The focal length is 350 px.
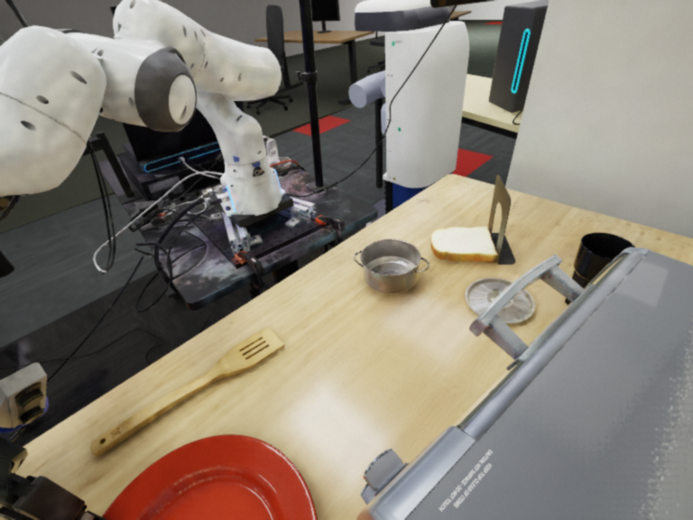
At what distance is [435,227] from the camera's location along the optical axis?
86.5cm

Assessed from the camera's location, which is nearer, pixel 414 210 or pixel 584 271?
pixel 584 271

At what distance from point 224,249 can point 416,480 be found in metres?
0.831

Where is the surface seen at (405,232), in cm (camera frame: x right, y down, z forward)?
(14.6, -6.8, 86.0)

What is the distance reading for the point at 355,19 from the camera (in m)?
1.336

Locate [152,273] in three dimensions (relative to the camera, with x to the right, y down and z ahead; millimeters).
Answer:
(-1166, 84, 2102)

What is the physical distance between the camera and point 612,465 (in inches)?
8.26

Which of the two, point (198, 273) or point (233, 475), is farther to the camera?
point (198, 273)

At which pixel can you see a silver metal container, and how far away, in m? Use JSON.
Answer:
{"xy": [400, 267], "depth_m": 0.754}

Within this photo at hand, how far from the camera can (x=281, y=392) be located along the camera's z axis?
54.2 centimetres

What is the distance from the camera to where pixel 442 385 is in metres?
0.529

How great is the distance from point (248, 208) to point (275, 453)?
650 mm

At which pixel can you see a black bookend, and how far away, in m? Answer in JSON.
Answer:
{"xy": [499, 240], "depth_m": 0.722}

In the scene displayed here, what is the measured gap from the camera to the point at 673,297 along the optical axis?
0.312 meters

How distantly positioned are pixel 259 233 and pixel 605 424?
88.7 cm

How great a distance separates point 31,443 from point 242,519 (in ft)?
1.164

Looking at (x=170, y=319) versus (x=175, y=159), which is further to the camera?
(x=170, y=319)

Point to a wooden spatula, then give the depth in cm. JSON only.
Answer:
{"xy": [233, 364], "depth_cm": 57.9}

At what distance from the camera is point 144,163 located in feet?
3.792

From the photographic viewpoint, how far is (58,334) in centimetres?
176.2
